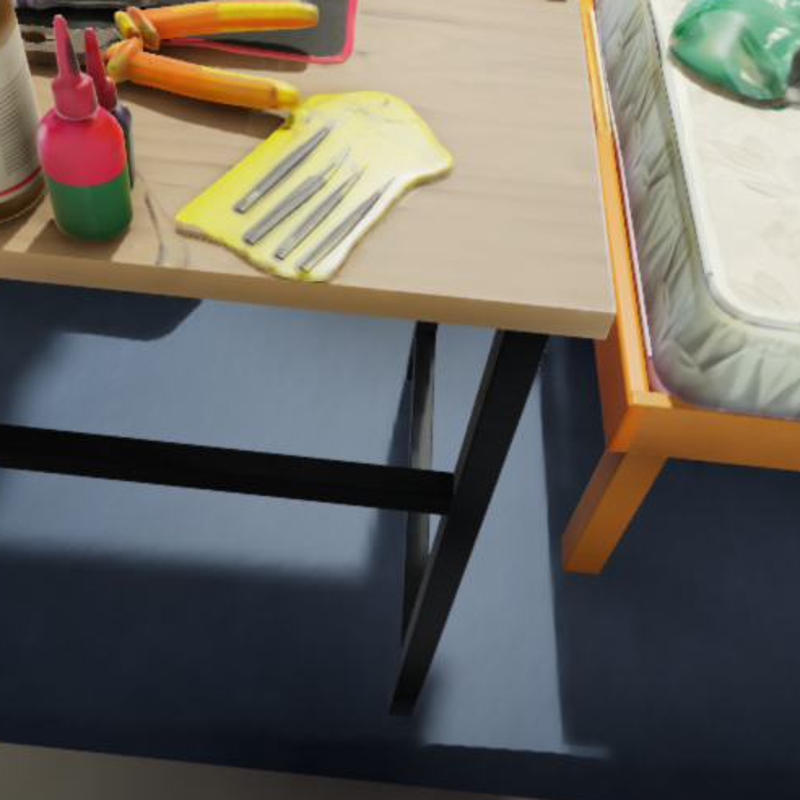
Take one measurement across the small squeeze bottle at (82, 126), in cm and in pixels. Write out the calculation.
Actual size ≈ 4.4 cm
Opposite edges: (36, 137), (115, 119)
Size in pixels = sqrt((115 - 36)^2 + (137 - 119)^2) = 81 px
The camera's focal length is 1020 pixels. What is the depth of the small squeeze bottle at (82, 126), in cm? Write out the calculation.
Depth = focal length * actual size / size in pixels = 1020 * 4.4 / 81 = 55.4 cm
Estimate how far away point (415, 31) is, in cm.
76.3
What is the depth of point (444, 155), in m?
0.67
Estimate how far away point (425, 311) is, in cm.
61.3
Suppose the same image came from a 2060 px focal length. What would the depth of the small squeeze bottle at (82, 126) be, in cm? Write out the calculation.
Depth = focal length * actual size / size in pixels = 2060 * 4.4 / 81 = 111.9 cm
